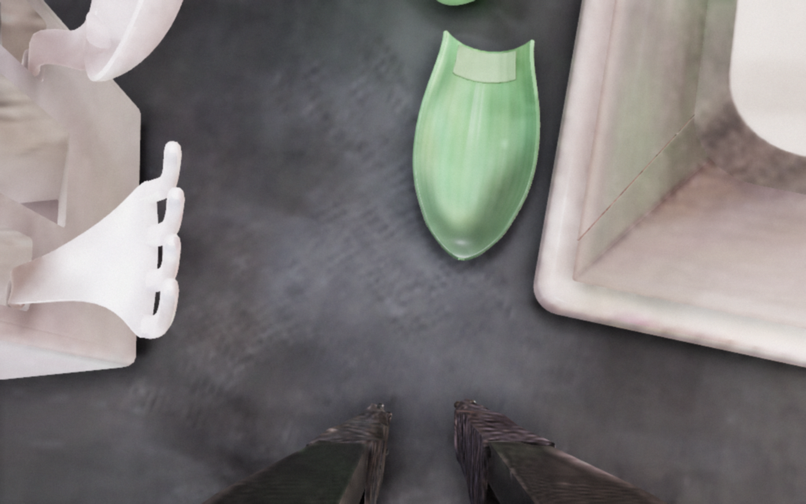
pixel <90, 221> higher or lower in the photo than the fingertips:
Higher.
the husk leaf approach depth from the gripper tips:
4.1 cm.
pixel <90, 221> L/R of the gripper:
Left.
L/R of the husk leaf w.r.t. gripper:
Right.
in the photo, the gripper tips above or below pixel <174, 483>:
Above.
